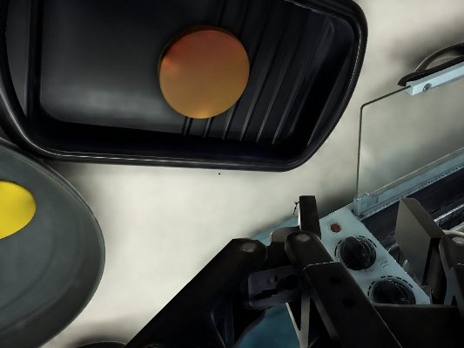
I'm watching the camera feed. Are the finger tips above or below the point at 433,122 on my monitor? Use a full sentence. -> In the frame, the finger tips are below the point at 433,122.
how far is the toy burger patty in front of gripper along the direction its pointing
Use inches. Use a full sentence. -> The fingertips would come level with the toy burger patty after a forward move of 4.8 inches.
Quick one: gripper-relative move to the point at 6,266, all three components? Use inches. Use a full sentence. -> My fingers reach the point at 6,266 once I move 10.0 inches to the left, 3.5 inches down and 3.4 inches forward.
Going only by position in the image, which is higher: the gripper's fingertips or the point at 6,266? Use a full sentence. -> In the image, the gripper's fingertips appear higher than the point at 6,266.
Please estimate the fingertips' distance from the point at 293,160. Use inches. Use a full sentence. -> The distance separating the point at 293,160 from the fingertips is 6.6 inches.
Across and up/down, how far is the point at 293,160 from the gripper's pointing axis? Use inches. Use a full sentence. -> The alignment correction needed for the point at 293,160 in the tool frame is 1.0 inches to the left and 1.0 inches down.
